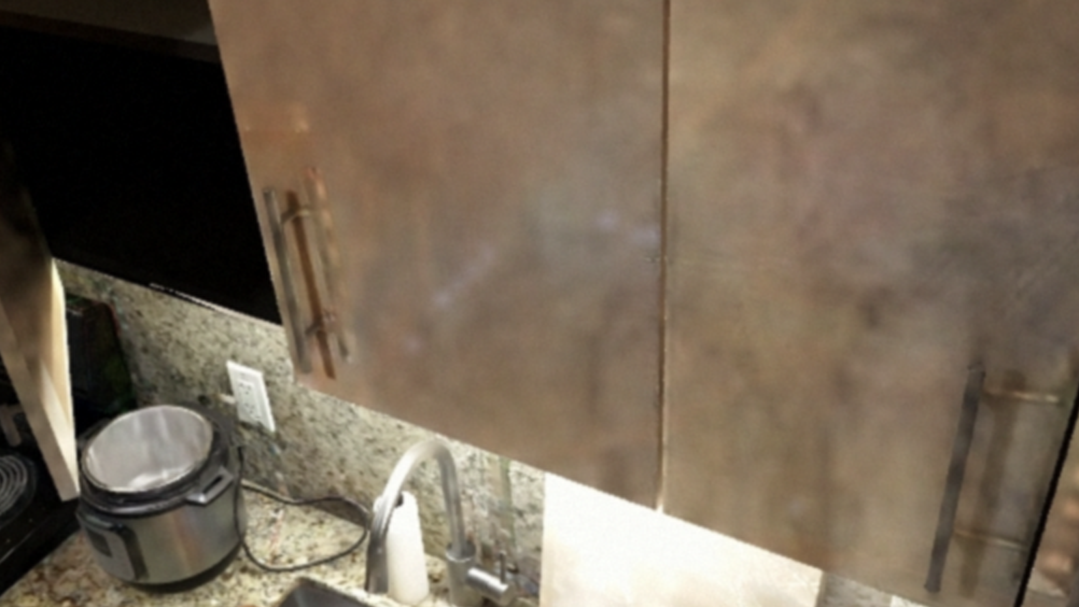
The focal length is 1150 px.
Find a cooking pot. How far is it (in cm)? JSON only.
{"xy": [159, 456], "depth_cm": 185.7}
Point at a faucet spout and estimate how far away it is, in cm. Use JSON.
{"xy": [400, 471], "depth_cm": 140.4}
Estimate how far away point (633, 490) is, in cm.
97.6
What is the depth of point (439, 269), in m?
0.962
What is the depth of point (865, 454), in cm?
81.4
